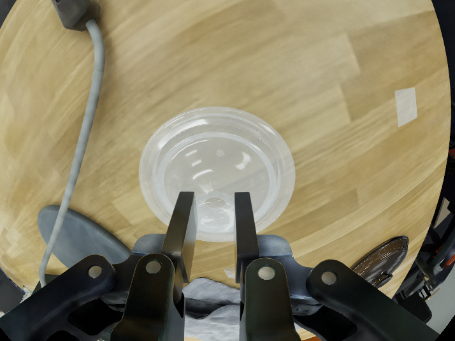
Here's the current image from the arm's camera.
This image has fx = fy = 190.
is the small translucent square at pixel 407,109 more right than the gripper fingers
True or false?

True

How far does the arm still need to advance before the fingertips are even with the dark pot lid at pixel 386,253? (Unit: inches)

0.6

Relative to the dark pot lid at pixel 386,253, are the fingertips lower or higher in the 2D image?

Higher

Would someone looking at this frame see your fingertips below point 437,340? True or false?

False

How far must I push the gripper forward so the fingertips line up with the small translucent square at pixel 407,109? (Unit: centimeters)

2.7

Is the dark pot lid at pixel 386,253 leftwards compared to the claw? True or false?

False

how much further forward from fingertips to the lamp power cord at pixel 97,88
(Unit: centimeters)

1.6

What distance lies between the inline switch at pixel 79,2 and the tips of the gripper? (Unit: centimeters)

13.3

